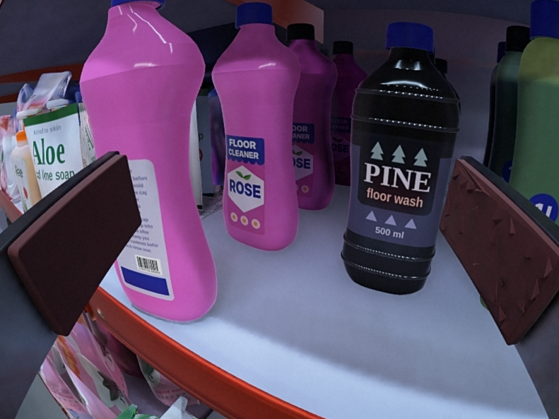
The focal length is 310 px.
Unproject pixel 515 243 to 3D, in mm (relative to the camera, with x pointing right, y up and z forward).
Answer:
(43, -6, 45)

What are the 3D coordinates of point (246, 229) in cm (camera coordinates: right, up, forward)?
(-3.0, -1.9, 28.0)

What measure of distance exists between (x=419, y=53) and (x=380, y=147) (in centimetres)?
6.7

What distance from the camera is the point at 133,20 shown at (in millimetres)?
126

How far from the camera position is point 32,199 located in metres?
0.270

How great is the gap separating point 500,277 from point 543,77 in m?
0.158

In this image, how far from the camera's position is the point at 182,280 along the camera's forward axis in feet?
0.576

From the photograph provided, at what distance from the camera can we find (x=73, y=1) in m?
0.282

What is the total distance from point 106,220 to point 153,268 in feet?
0.399

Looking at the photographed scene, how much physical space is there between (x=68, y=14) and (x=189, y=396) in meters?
0.632

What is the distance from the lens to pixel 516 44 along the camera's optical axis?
18.3cm

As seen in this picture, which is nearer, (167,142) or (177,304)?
(167,142)

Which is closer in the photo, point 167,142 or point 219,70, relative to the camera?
point 167,142

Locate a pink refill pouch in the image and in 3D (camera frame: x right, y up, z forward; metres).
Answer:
(104, 398), at (-0.231, -0.244, 0.302)

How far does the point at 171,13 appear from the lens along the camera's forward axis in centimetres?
45.2

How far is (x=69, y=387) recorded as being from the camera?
13.74 inches

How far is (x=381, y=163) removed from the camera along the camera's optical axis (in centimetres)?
18.5

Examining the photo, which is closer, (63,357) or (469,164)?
(469,164)
